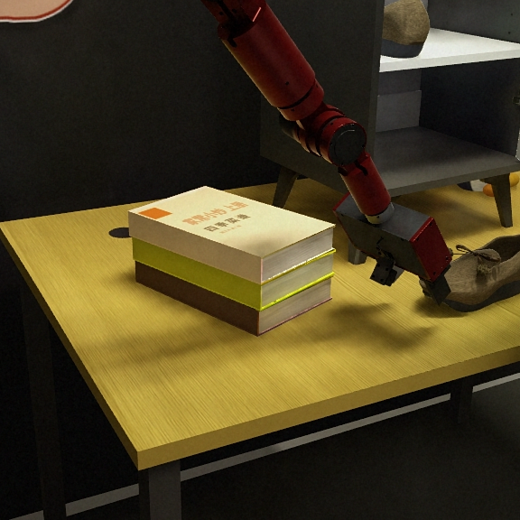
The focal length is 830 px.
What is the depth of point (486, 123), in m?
1.58
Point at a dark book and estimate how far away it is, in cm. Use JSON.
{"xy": [315, 296], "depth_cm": 123.7}
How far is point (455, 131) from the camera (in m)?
1.65
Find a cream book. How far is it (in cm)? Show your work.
Pixel: (217, 228)
Opposite edges: (139, 207), (314, 259)
Size in the image = sqrt((314 - 139)**2 + (259 - 207)**2) = 183 px
True size ~ 28.2 cm
Distance from the camera = focal length * true size / size in the image = 830 * 28.2 / 183 = 127.9 cm
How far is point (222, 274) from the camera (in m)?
1.17
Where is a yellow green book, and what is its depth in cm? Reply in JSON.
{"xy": [183, 271], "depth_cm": 122.1}
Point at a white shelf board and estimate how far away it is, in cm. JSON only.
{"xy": [441, 42], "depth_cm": 146.7}
